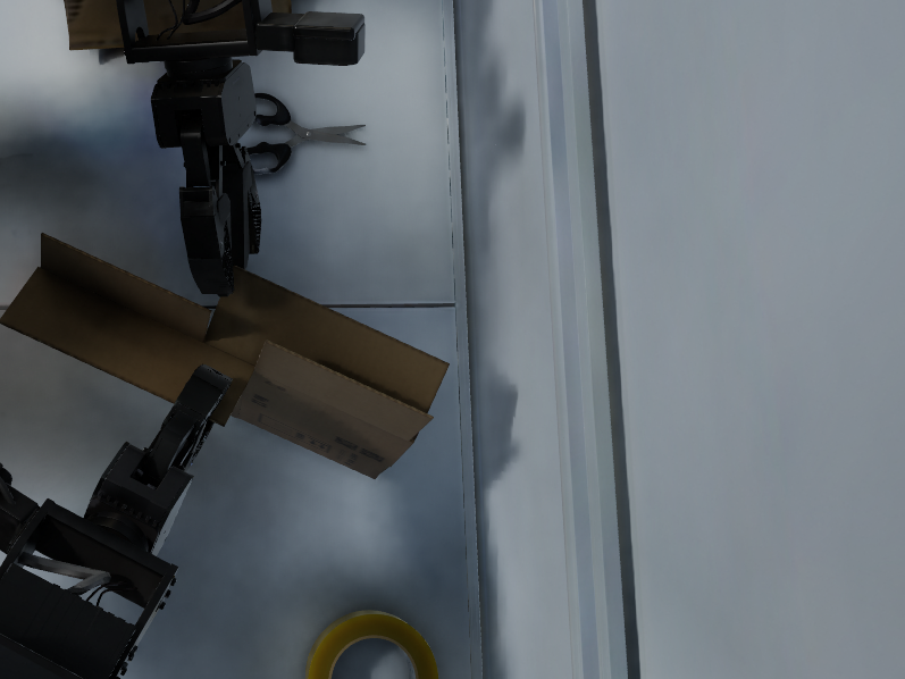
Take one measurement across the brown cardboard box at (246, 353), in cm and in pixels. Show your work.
Real size ≈ 33.1 cm
Endpoints: (40, 259), (418, 432)
Apparent size = √((418 − 40)² + (432 − 259)²) = 416 px
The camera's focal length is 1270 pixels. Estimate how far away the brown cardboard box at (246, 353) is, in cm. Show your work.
Depth = focal length × real size ÷ apparent size = 1270 × 33.1 ÷ 416 = 101.1 cm
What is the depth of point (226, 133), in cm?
91.2
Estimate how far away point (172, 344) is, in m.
1.02
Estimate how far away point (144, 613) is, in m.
0.80
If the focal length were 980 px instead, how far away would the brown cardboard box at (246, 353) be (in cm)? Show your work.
Depth = focal length × real size ÷ apparent size = 980 × 33.1 ÷ 416 = 78.0 cm
